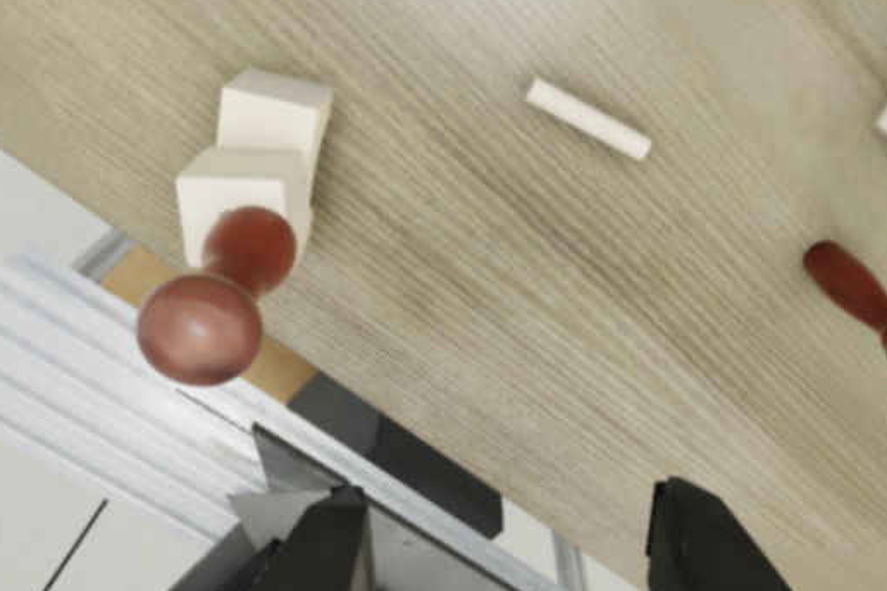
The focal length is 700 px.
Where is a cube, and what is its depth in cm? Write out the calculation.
Location: (238, 186)
Edge pixels: (179, 209), (306, 195)
Span in the image = √((306 - 179)² + (209 - 195)²) = 128 px
True span ≈ 3.8 cm
Distance = focal length × true span / span in the image = 700 × 3.8 / 128 = 20.8 cm
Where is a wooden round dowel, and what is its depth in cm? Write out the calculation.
Location: (539, 88)
Edge pixels: (527, 86), (647, 151)
Span in the image = √((647 - 527)² + (151 - 86)²) = 136 px
True span ≈ 4.9 cm
Distance = focal length × true span / span in the image = 700 × 4.9 / 136 = 25.2 cm
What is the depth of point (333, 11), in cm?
23.6
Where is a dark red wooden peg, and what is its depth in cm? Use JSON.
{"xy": [248, 243], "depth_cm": 18.4}
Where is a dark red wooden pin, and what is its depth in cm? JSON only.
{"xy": [870, 298], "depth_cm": 24.3}
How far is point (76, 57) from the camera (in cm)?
23.8
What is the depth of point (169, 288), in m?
0.154
